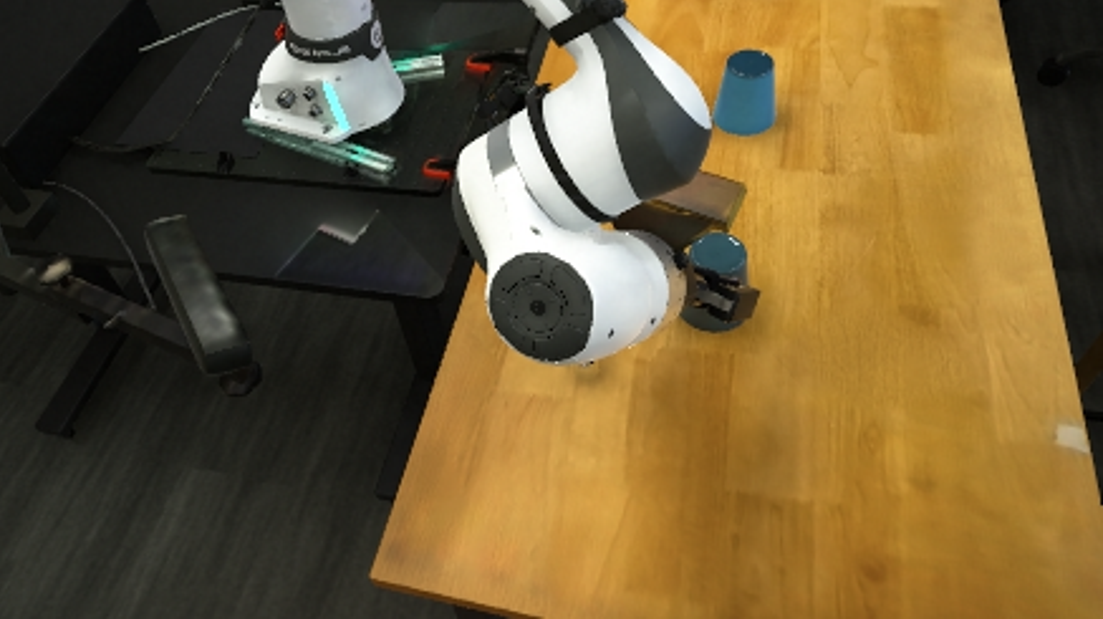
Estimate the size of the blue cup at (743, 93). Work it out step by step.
True size ≈ 10.4 cm
Edges: (743, 51), (743, 136)
Size in the image = 136 - 51 = 85 px
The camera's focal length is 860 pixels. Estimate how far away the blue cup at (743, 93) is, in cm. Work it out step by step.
Distance = focal length * true size / size in the image = 860 * 10.4 / 85 = 105.2 cm
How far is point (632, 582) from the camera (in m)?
0.74
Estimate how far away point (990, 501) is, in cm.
73.7
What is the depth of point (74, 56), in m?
1.33
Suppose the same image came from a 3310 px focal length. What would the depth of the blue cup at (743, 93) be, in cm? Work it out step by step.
Distance = focal length * true size / size in the image = 3310 * 10.4 / 85 = 405.0 cm
